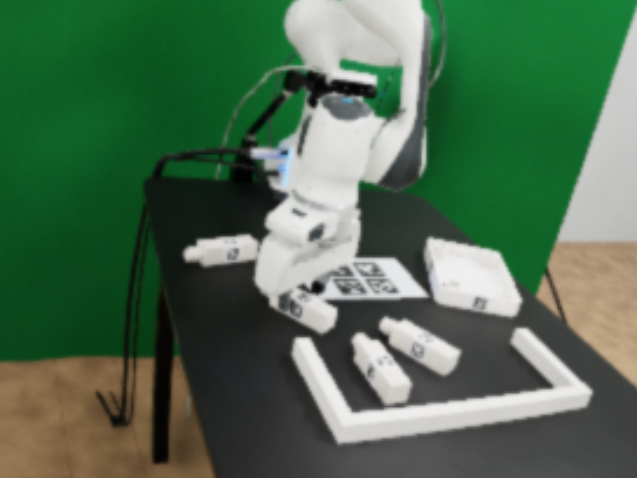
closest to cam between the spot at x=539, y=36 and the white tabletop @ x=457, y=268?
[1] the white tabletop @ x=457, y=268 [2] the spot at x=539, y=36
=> 1
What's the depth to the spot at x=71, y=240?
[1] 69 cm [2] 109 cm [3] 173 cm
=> 3
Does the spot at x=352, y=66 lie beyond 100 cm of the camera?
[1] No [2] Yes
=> 2
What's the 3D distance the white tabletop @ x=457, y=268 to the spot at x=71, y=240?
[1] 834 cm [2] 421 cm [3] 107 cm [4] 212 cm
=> 3
